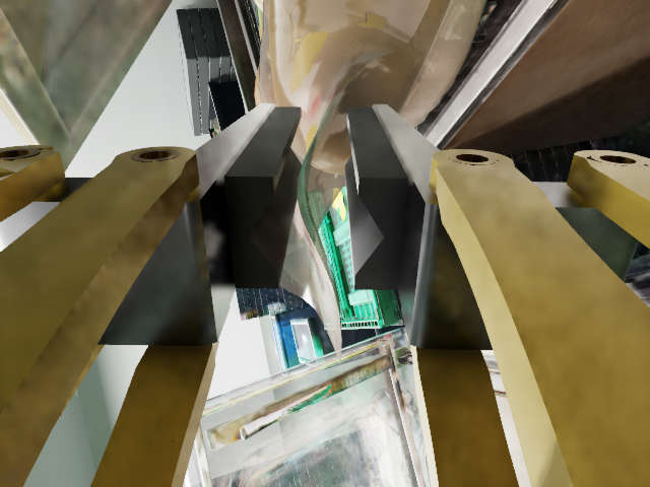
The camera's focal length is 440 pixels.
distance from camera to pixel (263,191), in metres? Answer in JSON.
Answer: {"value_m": 0.068}
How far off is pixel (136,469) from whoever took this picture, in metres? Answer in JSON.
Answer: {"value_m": 0.046}
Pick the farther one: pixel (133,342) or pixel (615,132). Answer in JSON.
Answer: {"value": "pixel (615,132)"}
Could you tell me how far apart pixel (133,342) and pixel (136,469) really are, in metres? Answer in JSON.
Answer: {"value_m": 0.021}
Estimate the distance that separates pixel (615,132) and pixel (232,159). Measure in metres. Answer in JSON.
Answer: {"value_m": 1.058}
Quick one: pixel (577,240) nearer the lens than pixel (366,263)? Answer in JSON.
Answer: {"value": true}
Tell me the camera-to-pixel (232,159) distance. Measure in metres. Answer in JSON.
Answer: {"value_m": 0.073}
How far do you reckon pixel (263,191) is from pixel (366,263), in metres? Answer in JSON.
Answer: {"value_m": 0.021}
